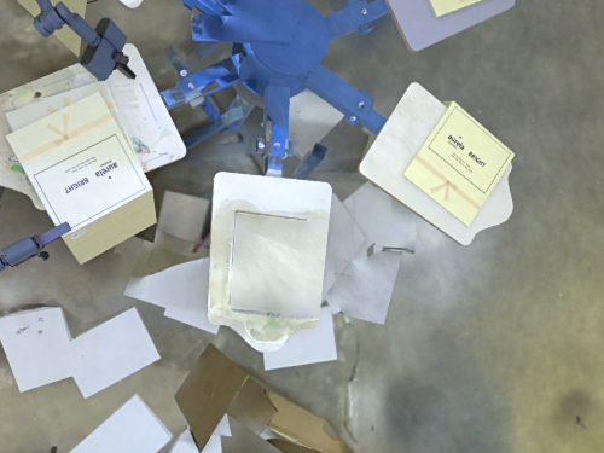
<question>Can you tell if the sheet located at 163,272 is closer to the camera than the gift box located at 70,140? Return a boolean.</question>
<answer>false</answer>
<question>Looking at this photo, what's the depth of the point at 71,112?</question>
<answer>6.1 feet.</answer>
<question>distance camera the rectangular slab located at 36,112</question>
<answer>The camera is 6.0 feet from the rectangular slab located at 36,112.</answer>
<question>Is it more than 20 feet from the camera to the point at 494,13? Return a boolean.</question>
<answer>false</answer>
<question>Which is farther out, the point at 305,83 or the point at 359,205?</question>
<answer>The point at 359,205 is farther.</answer>
